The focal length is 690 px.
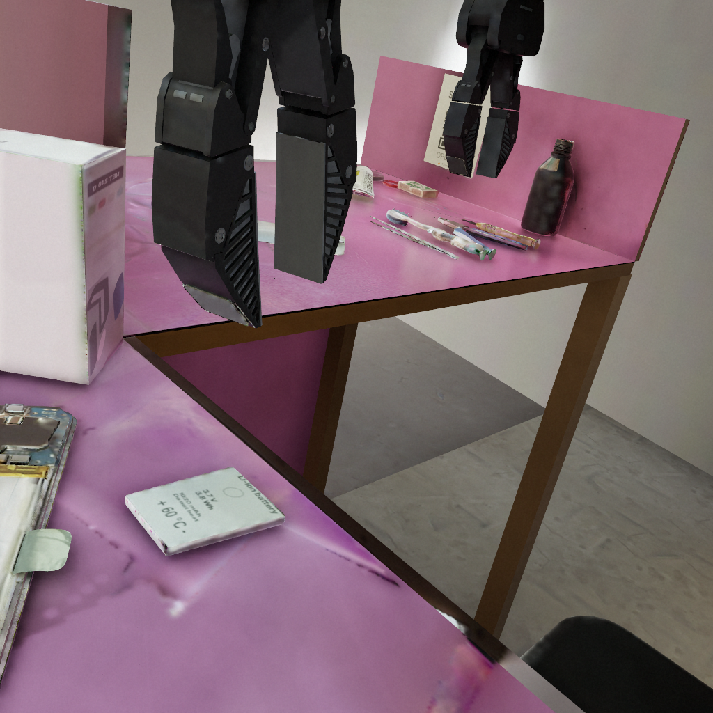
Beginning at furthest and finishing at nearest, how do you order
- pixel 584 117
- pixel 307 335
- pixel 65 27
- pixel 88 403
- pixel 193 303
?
pixel 307 335, pixel 584 117, pixel 193 303, pixel 65 27, pixel 88 403

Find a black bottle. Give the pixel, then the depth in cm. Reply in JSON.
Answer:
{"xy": [549, 187], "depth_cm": 90.5}

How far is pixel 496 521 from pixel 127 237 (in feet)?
4.052

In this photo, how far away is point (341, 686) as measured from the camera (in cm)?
21.7

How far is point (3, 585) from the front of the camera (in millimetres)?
219

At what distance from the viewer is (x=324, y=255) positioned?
31.3cm

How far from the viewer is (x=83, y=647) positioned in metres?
0.213

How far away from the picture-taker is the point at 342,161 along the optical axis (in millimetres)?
302

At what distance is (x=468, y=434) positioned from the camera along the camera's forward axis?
216.1 centimetres

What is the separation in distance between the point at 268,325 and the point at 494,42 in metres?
0.411

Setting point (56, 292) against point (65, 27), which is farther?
point (65, 27)

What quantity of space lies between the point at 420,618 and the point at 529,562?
1331 mm

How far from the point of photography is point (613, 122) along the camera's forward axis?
0.884 metres

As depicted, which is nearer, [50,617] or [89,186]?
[50,617]

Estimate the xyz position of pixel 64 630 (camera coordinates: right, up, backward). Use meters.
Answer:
(-0.092, -0.086, -0.217)

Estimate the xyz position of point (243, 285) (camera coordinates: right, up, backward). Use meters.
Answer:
(-0.044, 0.027, -0.266)

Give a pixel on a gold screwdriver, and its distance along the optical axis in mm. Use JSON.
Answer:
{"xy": [527, 239], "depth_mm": 846}

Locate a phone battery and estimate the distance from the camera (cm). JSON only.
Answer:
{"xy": [209, 514], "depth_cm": 27.2}

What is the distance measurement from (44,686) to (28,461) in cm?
10.5

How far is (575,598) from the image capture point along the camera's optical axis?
1.407 metres
